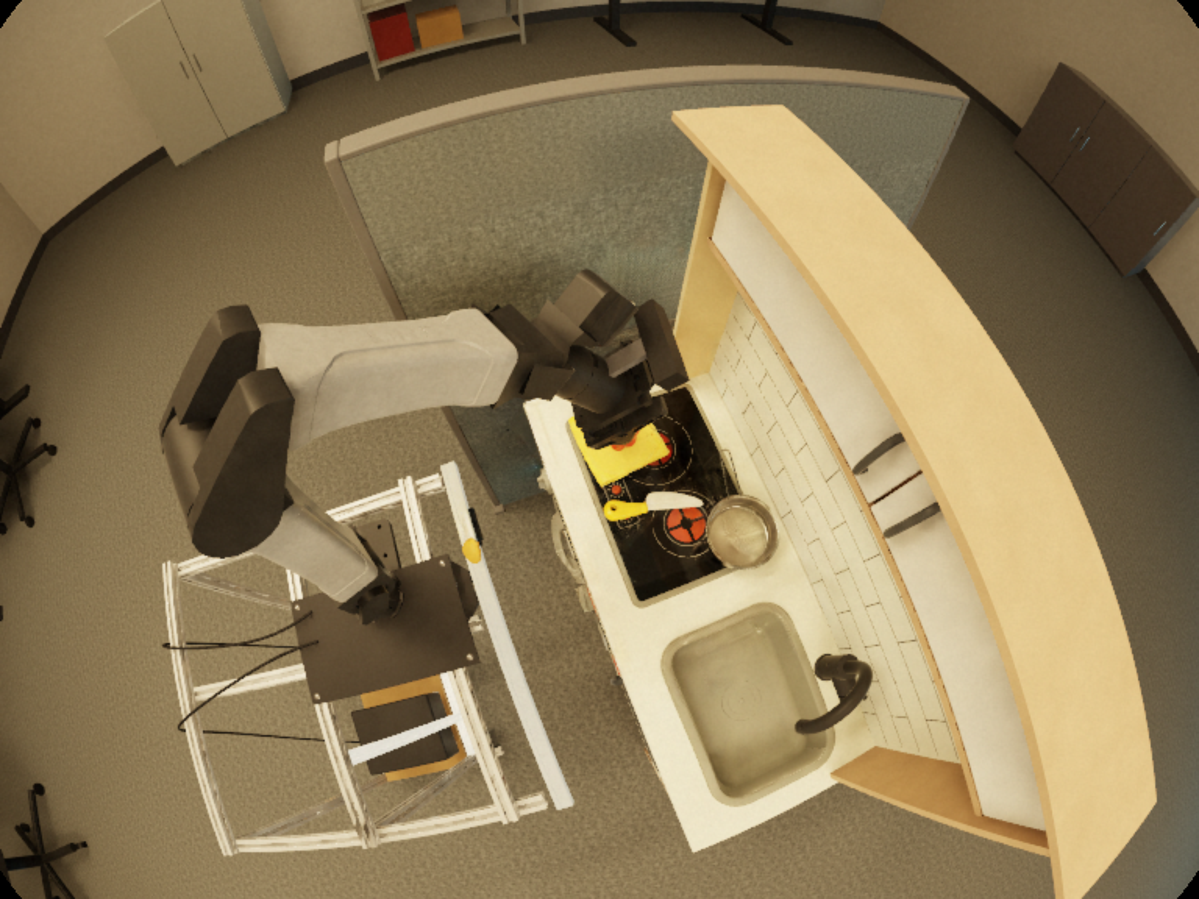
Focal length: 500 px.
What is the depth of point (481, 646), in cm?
121.3
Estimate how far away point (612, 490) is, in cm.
66.5
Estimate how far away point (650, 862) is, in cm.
98.3
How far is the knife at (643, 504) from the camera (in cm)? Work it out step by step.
Physical size ≈ 12.3 cm
Edge pixels: (604, 511), (694, 496)
Apparent size = √((694 - 604)² + (511 - 496)²) = 91 px
Depth = focal length × physical size / apparent size = 500 × 12.3 / 91 = 67.6 cm
